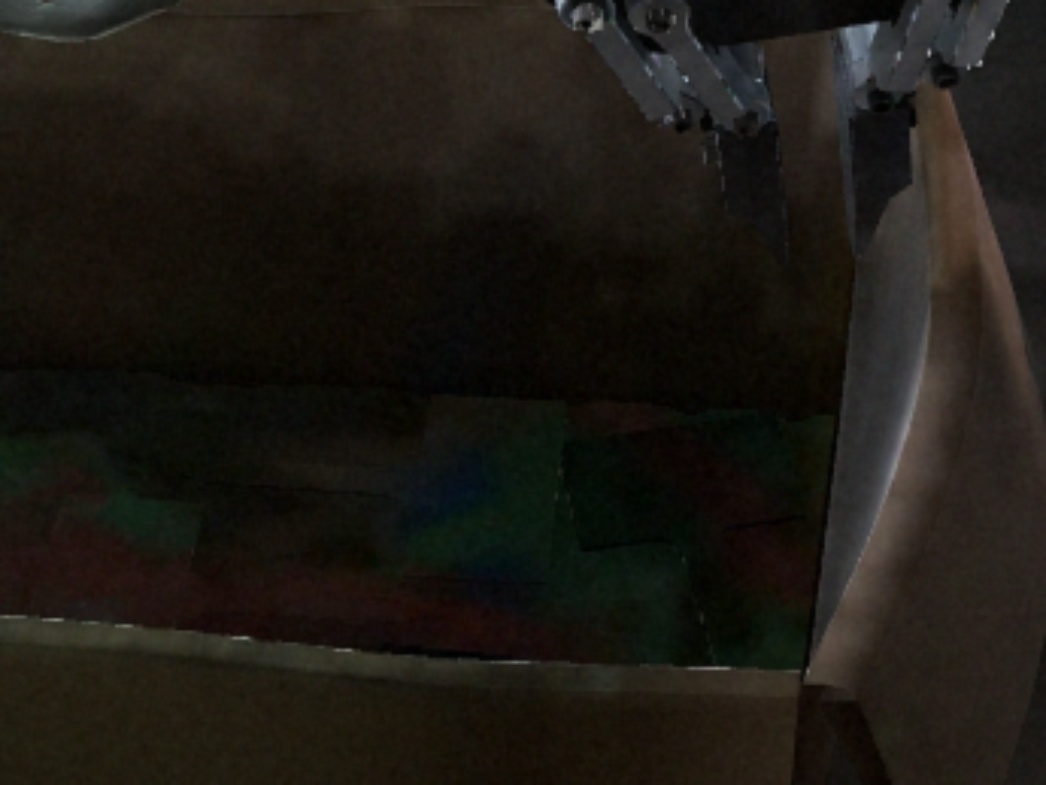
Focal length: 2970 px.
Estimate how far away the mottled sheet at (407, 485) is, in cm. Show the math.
True size ~ 10.4 cm
Edge pixels: (176, 472), (557, 494)
Apparent size = sqrt((557 - 176)**2 + (494 - 472)**2) = 382 px
Distance = focal length * true size / apparent size = 2970 * 10.4 / 382 = 80.9 cm
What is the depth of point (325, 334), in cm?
82.0
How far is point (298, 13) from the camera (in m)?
0.741
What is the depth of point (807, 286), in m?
0.800
